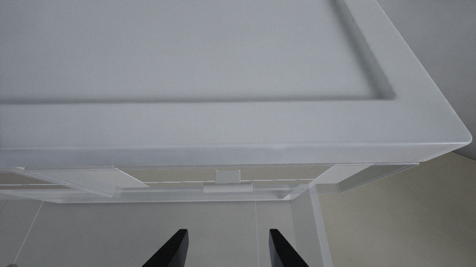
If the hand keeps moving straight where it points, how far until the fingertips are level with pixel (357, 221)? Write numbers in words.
one hundred thirty-nine millimetres
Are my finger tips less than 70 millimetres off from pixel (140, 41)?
no
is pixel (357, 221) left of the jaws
no
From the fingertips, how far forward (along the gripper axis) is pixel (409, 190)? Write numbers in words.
one hundred sixty-nine millimetres
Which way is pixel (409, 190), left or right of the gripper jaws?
right
